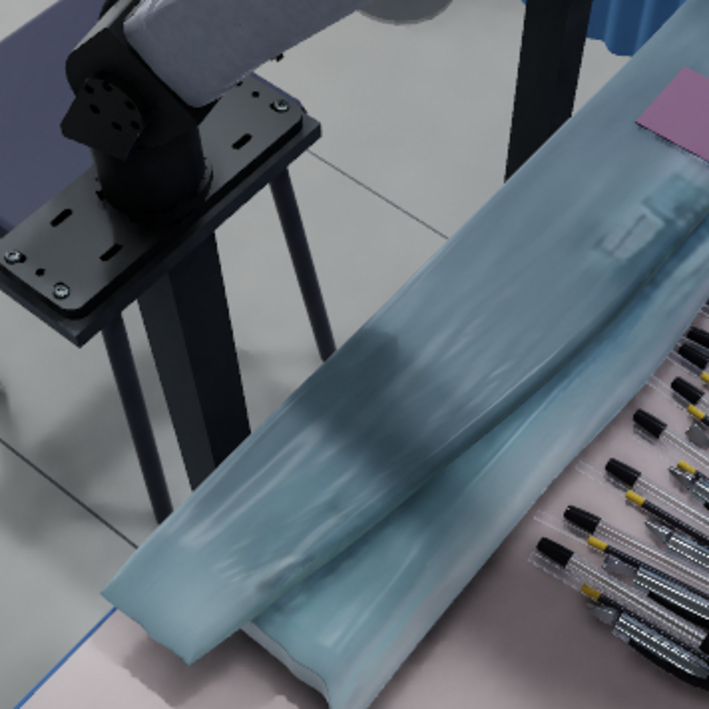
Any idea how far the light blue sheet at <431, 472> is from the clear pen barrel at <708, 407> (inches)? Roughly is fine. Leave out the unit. 7
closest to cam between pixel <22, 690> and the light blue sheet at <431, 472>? light blue sheet at <431, 472>
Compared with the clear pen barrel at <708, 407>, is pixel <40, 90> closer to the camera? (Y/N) N
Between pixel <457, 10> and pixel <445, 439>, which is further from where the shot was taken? pixel <457, 10>
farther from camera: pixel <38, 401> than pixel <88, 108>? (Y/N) Y
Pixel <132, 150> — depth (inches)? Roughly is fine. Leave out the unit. 26
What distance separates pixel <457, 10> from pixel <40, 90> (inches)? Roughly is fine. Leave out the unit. 36
